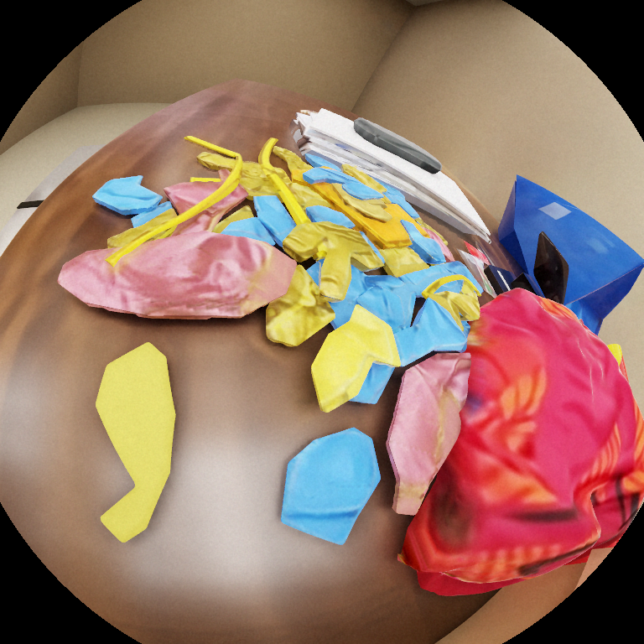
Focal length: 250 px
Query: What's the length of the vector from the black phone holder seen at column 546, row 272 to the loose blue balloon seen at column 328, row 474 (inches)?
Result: 14.9 in or so.
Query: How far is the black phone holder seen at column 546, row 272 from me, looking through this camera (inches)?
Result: Estimated at 10.1 in.
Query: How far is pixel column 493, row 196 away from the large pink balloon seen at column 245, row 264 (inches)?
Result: Somewhere around 57.2 in.
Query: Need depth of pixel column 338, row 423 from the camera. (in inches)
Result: The depth is 4.4 in.
